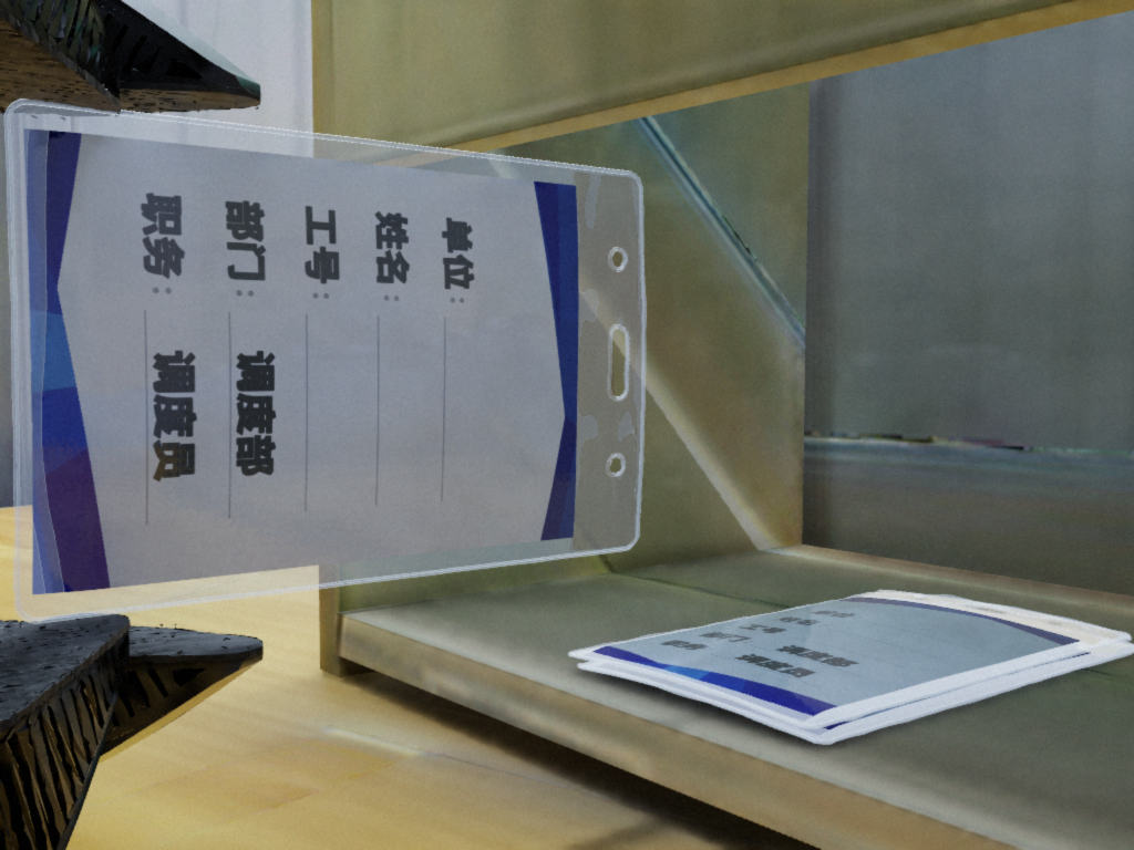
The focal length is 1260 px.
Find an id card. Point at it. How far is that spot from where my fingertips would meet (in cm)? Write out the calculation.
Where the fingertips would meet: pixel (127, 367), depth ≈ 19.9 cm
Id card: pixel (475, 427), depth ≈ 22.3 cm
Forward = object depth - fingertip depth = 22.3 - 19.9 = 2.4 cm
Right of the fingertips ≈ 5.3 cm
Down from the fingertips ≈ 1.0 cm
Distance = √(forward² + right² + down²) = √(2.4² + 5.3² + 1.0²) = 5.9 cm
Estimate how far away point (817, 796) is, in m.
0.218
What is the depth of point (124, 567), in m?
0.187
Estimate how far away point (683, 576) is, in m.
0.410
